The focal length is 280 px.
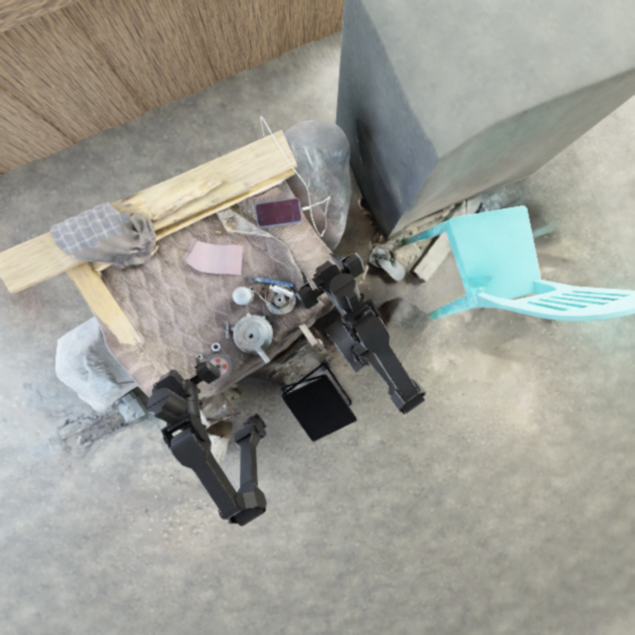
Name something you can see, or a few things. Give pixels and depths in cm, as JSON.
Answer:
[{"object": "black folding stool", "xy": [326, 406], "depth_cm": 130.6}, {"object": "pink sheet", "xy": [220, 254], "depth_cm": 99.5}, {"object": "turquoise plastic chair", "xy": [508, 252], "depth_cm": 109.3}, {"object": "grey rag", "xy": [101, 241], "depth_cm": 86.0}, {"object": "short pale plank", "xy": [116, 323], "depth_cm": 92.5}]

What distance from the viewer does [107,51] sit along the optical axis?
1122 mm

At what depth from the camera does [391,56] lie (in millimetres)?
836

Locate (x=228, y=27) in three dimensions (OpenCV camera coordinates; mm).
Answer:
(-394, -1288, 1239)

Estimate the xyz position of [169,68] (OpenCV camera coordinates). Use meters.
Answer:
(-0.683, -1.144, 1.285)

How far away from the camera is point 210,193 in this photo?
2.943 ft

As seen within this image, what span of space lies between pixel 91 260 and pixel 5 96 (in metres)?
0.907

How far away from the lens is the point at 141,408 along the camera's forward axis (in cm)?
143.0

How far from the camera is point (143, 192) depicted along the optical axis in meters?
0.879

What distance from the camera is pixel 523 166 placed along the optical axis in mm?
1297

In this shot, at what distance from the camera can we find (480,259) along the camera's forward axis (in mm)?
1089

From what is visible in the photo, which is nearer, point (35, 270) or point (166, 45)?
point (35, 270)

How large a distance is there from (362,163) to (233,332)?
101.0cm

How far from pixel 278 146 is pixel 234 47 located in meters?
0.916

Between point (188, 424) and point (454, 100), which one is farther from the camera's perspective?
point (454, 100)

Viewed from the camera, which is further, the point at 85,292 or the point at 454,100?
the point at 85,292

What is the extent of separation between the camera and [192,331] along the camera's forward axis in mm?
1020

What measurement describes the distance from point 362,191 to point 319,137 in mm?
468
